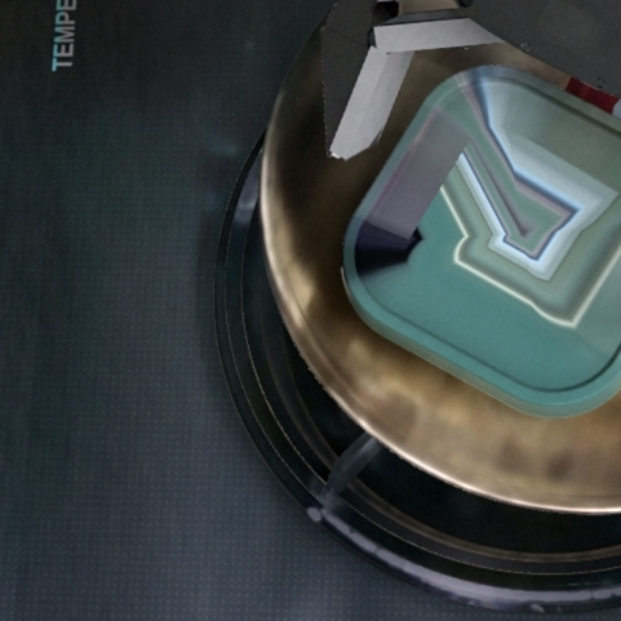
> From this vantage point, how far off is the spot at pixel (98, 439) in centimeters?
Somewhere near 83 cm.
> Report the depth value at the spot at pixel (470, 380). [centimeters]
The spot at pixel (470, 380) sits about 79 cm away.
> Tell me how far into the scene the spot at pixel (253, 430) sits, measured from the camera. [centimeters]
Around 82 cm.
